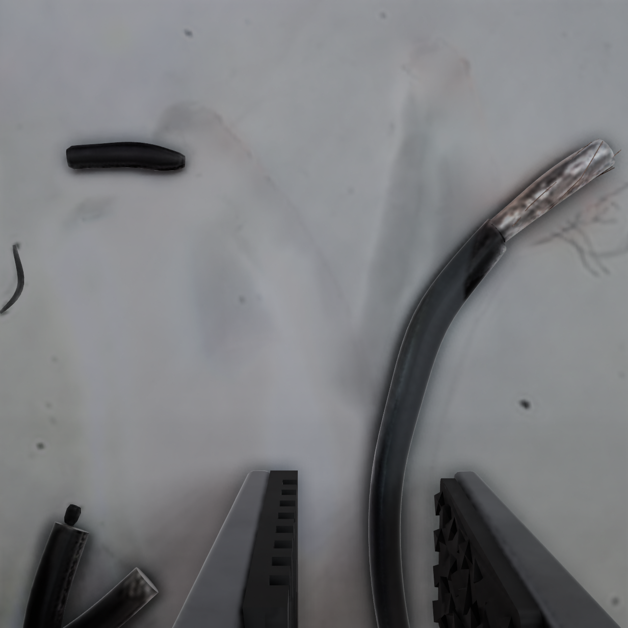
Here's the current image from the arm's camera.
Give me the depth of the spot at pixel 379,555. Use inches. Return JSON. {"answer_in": 4.2}
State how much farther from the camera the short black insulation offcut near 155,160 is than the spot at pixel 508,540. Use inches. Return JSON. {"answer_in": 1.2}
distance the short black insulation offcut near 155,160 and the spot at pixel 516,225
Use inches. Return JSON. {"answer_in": 2.2}
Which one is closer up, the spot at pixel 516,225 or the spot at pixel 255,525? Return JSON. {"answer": "spot at pixel 255,525"}
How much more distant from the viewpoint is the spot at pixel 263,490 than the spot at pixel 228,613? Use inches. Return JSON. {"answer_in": 1.2}
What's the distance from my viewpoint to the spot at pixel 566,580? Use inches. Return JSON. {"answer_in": 2.5}
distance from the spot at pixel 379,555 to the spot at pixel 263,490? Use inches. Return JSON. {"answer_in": 1.1}
